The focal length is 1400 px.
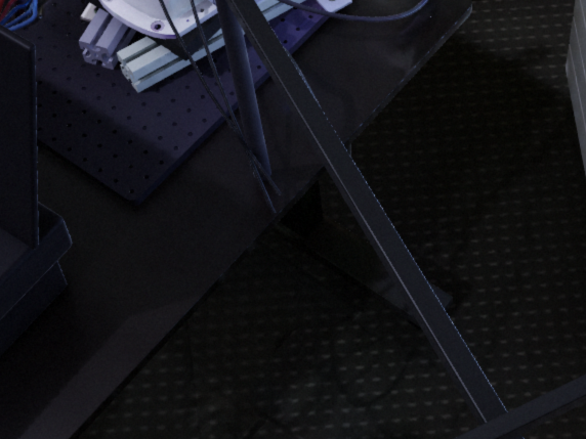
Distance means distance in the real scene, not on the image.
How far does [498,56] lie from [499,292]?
51.9 centimetres

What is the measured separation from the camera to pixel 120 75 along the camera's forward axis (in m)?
1.752

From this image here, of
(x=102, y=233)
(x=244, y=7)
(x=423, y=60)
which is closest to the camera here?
(x=244, y=7)

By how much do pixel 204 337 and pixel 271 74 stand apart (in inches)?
46.78

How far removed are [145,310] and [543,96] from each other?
49.13 inches

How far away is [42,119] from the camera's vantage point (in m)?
1.725

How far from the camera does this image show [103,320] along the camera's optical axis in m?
1.582

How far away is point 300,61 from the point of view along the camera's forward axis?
5.762ft

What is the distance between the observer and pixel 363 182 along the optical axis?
117.6cm

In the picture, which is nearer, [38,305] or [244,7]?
[244,7]

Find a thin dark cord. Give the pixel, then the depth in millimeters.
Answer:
(316,10), 1714 millimeters

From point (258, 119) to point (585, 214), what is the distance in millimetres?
1061

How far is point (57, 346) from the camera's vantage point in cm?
157.0

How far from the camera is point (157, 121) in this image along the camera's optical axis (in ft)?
5.606

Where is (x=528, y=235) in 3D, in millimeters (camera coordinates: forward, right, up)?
(2447, 412, -30)

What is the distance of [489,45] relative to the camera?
268.4cm

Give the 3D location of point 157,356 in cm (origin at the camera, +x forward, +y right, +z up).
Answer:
(238.1, -22.4, -22.8)

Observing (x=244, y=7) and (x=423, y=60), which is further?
(x=423, y=60)
